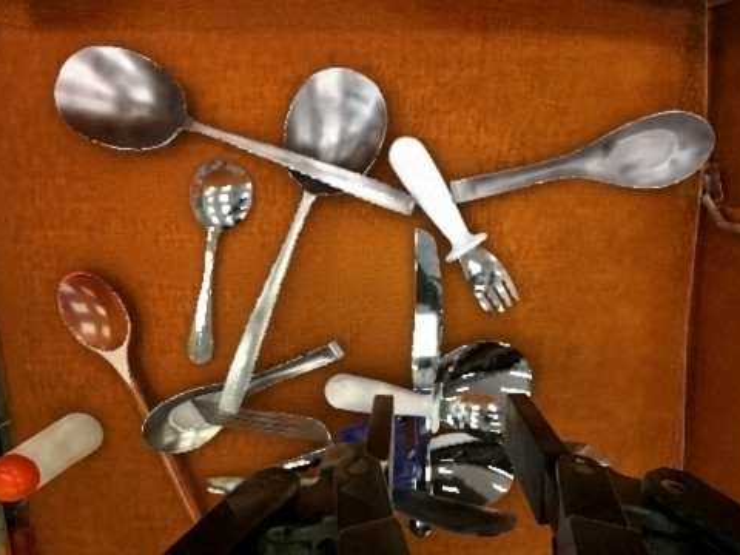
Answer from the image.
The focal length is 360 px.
**Which is closer to the manipulator's fingertips, the wooden spoon near (113, 341) or the table knife near (427, 352)? Reply in plain English.**
The table knife is nearest.

**Which is closer to the manipulator's fingertips, the thin beige cable near (713, 210) or the serving spoon near (111, 82)? Reply in plain English.**
The thin beige cable is nearest.

**Which is closer to the manipulator's fingertips, the spot at pixel (84, 446) or the spot at pixel (598, 156)? Reply in plain English.**
The spot at pixel (598, 156) is nearest.

**How far does the arm still need to advance before the fingertips are even with the metal spoon near (674, 156)? Reply in plain English.**
Something like 11.5 cm.

